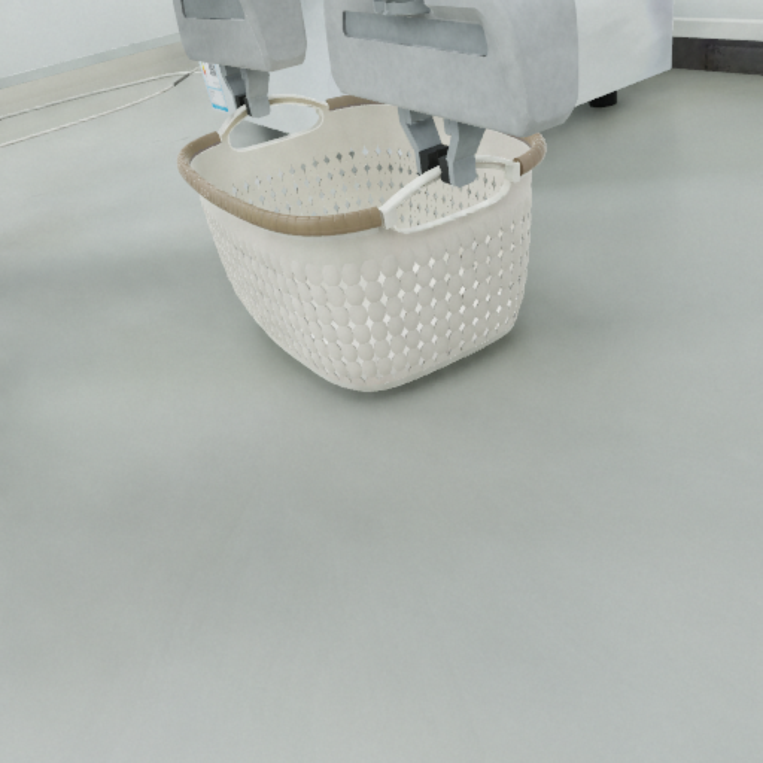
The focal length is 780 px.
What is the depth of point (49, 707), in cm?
41.0
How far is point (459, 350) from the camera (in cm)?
60.6
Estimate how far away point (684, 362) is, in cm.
57.4
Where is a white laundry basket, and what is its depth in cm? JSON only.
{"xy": [347, 291], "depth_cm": 53.2}
